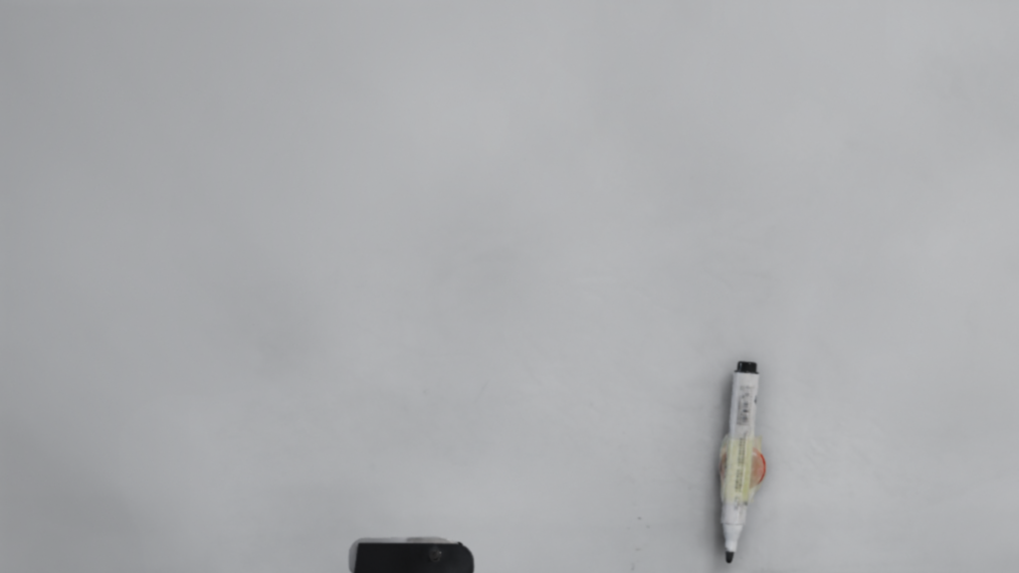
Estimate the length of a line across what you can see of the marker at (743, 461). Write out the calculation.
True size ≈ 10.6 cm
Opposite edges: (743, 361), (743, 525)
Size in the image = 525 - 361 = 164 px
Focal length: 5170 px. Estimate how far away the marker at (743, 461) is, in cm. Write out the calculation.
Distance = focal length · true size / size in the image = 5170 · 10.6 / 164 = 334.2 cm
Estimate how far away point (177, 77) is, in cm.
334.4
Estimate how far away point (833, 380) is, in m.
3.359
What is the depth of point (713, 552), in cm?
336.1
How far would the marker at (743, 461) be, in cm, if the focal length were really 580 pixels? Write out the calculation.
Distance = focal length · true size / size in the image = 580 · 10.6 / 164 = 37.5 cm
